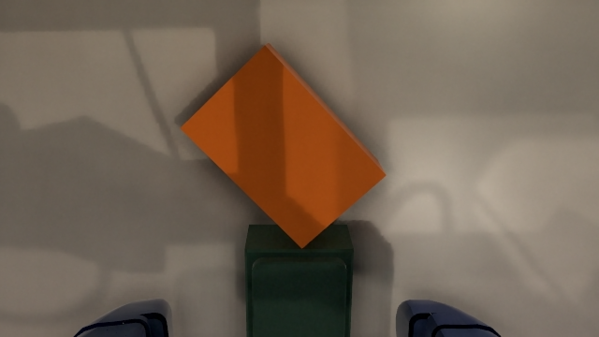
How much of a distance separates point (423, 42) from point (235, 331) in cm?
5.7

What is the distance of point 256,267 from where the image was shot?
0.075 metres

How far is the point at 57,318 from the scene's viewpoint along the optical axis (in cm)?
9.0

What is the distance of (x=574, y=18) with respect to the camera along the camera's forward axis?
0.078 metres

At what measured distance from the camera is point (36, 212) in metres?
0.084

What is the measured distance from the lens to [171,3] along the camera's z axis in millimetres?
76

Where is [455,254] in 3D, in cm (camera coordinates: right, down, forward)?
(2.6, 1.4, 8.8)

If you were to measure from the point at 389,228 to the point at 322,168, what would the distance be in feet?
0.067

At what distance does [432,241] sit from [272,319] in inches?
1.15

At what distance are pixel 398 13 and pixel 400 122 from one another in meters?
0.016

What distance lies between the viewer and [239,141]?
0.236 ft

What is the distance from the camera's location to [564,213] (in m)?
0.086

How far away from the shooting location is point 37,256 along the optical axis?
0.087m

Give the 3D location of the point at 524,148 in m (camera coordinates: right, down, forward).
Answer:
(0.035, -0.003, 0.083)

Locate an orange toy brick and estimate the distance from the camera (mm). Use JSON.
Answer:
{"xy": [310, 165], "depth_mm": 73}
